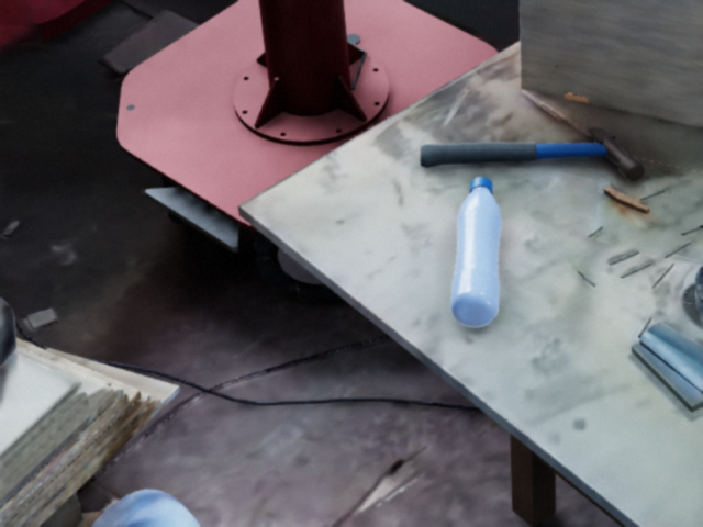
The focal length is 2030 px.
**Has the small brown tapered block at (623,200) got more than 20 feet of space between it and the camera?**
no

**what depth is the small silvery ridged strips at (676,365) at
Report lengths in feet.**
It's about 7.7 feet away.

**How far away from the viewer does the surface at (18,314) sit? Report lengths in feet.**
10.7 feet from the camera.

**Between the light blue bottle at (476,312) and the small silvery ridged strips at (676,365), how far is it? Report lengths in feet.**
Just about 0.8 feet.

**Depth-wise, the light blue bottle at (476,312) or the surface at (366,116): which comes first?**
The light blue bottle at (476,312).

**How do the surface at (560,217) and the surface at (322,369) compare, which is closer to the camera?**
The surface at (560,217) sits closer.

**Let me know the depth of the surface at (445,404). Report lengths in feet.**
I'd say 10.0 feet.

**I'd like to know the distance between the small brown tapered block at (623,200) and the surface at (73,153). Report lengths in feet.**
Roughly 4.3 feet.

